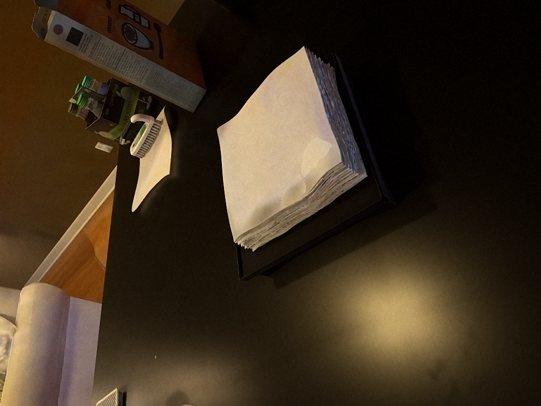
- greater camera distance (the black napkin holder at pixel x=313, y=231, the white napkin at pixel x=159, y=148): the white napkin
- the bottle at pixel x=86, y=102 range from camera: 102.1 centimetres
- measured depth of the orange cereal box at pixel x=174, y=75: 83.1 centimetres
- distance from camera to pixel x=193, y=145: 84.5 centimetres
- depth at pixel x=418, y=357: 36.3 centimetres
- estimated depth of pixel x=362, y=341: 41.1 centimetres
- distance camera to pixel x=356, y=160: 42.4 centimetres
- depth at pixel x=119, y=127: 106.3 centimetres
